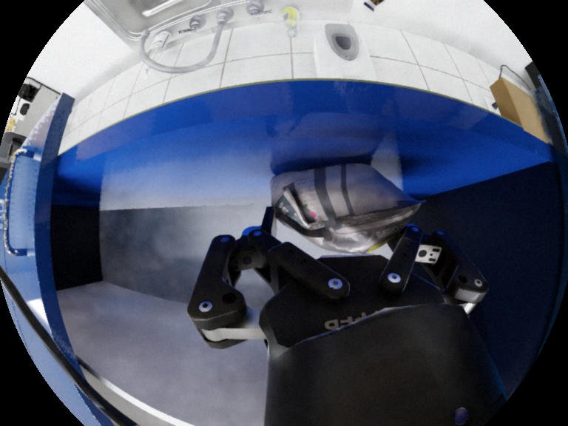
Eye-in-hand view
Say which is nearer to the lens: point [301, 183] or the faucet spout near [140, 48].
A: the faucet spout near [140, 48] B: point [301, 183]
B
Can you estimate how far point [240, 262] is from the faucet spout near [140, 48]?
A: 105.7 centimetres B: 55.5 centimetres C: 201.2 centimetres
B
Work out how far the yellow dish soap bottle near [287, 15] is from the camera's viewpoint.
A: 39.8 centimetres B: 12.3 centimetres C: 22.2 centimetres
A
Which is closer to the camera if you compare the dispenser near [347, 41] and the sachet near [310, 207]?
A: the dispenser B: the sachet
B
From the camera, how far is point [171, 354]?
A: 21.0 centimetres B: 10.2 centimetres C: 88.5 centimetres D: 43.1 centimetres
A
